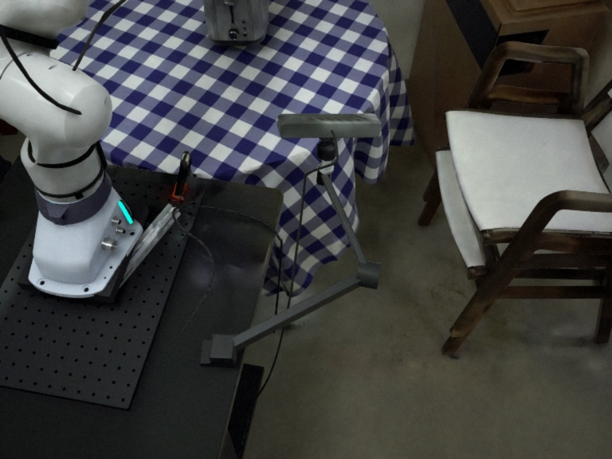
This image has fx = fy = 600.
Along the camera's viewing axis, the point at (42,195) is 1.0 m out.
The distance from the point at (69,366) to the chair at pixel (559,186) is 1.3 m.
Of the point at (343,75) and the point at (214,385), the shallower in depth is the point at (214,385).
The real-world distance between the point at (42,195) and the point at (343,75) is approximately 0.8 m.
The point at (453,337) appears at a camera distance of 1.8 m.
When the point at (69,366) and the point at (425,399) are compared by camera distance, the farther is the point at (425,399).
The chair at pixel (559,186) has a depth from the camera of 1.6 m.
